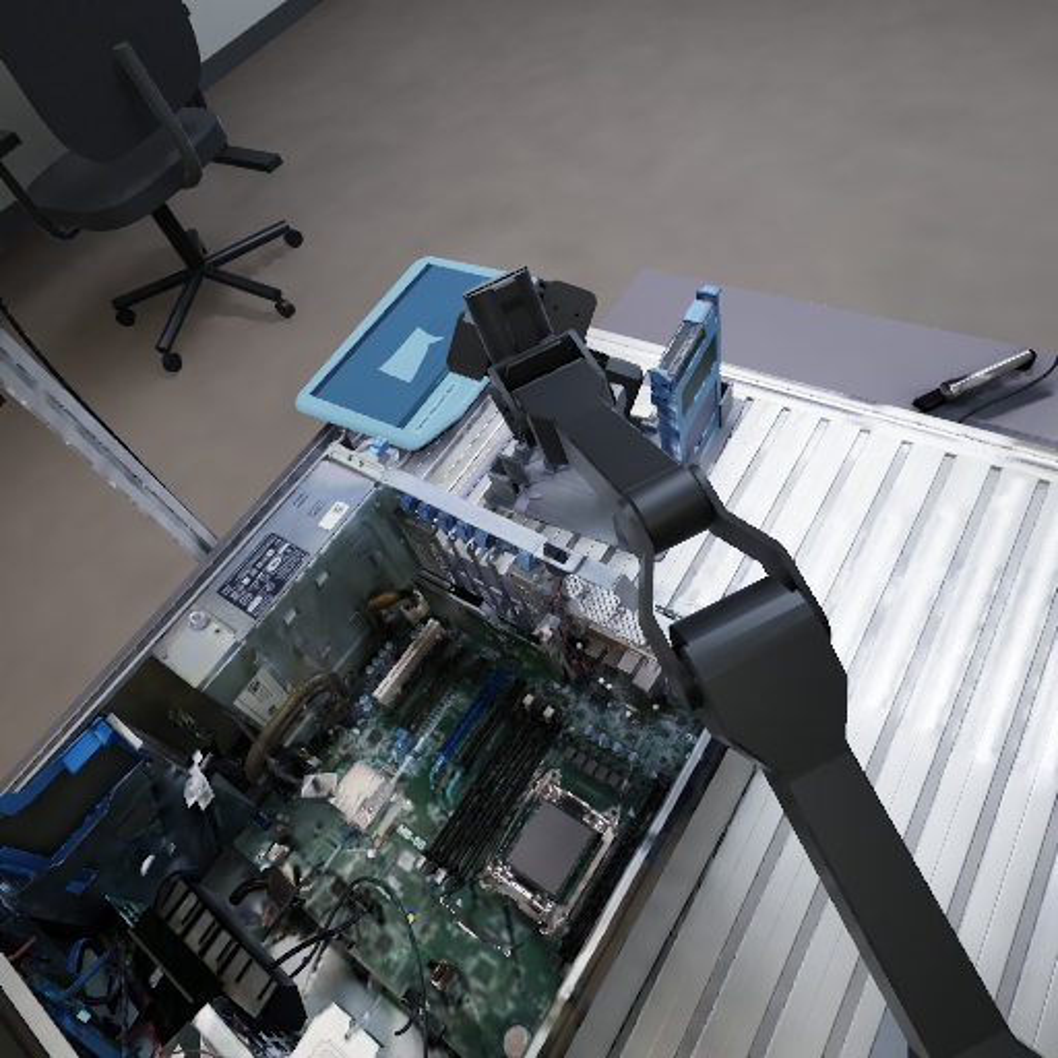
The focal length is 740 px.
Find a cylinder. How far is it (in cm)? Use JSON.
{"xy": [926, 403], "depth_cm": 109.6}
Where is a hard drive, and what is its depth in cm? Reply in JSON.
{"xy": [676, 401], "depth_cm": 64.4}
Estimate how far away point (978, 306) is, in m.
1.66
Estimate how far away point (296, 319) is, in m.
2.21
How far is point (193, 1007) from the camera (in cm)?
48.7
